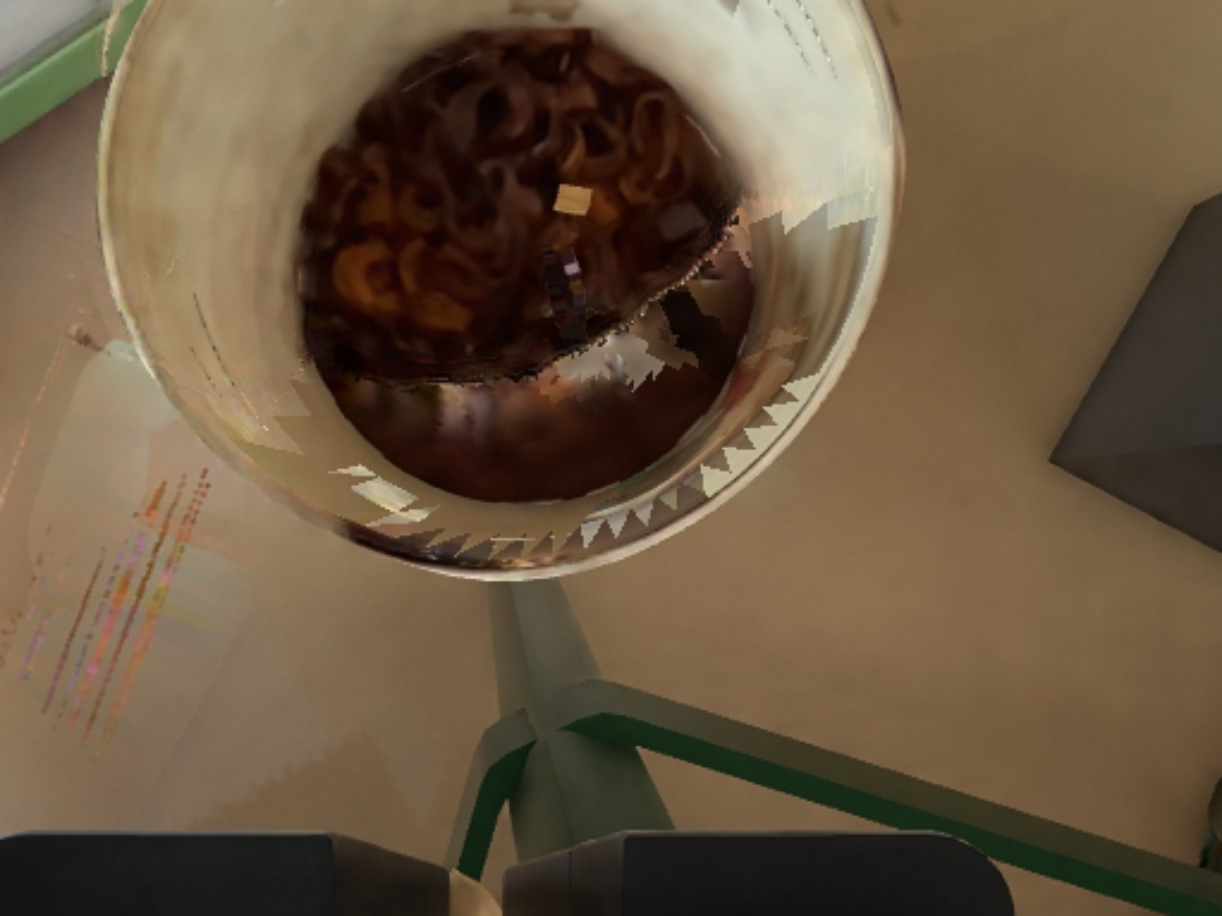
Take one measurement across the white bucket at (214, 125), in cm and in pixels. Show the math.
Physical size ≈ 24.5 cm
Opposite edges: (110, 290), (879, 290)
Size in the image = 879 − 110 = 769 px
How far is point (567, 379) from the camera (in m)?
0.61
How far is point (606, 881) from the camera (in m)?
0.11
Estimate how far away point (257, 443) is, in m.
0.47
